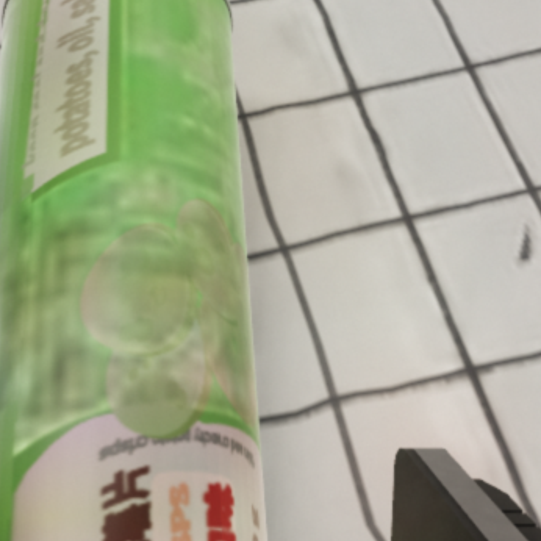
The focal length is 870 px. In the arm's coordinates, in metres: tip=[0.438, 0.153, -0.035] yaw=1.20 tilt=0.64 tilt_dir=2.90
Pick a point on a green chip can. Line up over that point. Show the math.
Green chip can: at (132, 252)
Where the gripper would land: (137, 502)
Gap right in the picture ~ -0.001 m
Gap up in the picture ~ 0.049 m
Picture right, in the arm's axes = (cos(yaw), sin(yaw)) = (cos(1.20), sin(1.20)) = (0.362, 0.932)
Picture up, in the arm's axes = (-sin(yaw), cos(yaw)) = (-0.932, 0.362)
Move = gap right * picture right + gap up * picture up = -0.001 * (0.362, 0.932) + 0.049 * (-0.932, 0.362) = (-0.046, 0.017) m
New position = tip + move = (0.438, 0.153) + (-0.046, 0.017) = (0.392, 0.170) m
Length of the move = sqrt((-0.046)**2 + 0.017**2) = 0.049 m
Lined up to begin with (within 0.02 m)? 0.049 >= 0.02, so no
